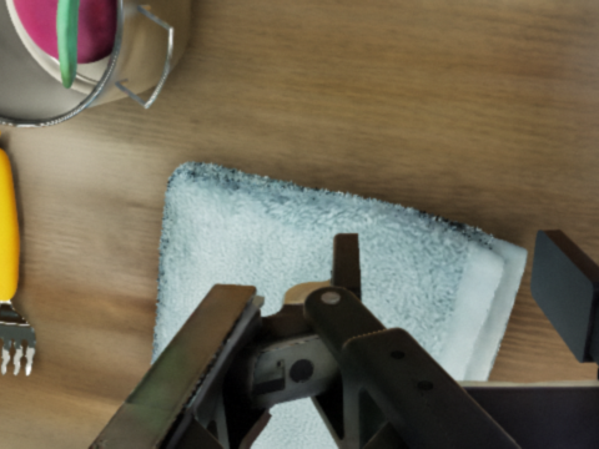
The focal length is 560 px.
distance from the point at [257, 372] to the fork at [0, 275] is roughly 252 millimeters
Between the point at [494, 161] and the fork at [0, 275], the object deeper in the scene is the fork at [0, 275].
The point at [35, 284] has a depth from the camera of 329 millimeters.
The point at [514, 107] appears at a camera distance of 234 millimeters.
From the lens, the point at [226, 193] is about 249 millimeters away.
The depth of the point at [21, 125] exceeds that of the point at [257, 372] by 99 millimeters.
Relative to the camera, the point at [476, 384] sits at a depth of 98 millimeters.
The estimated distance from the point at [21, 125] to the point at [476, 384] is 191 millimeters.
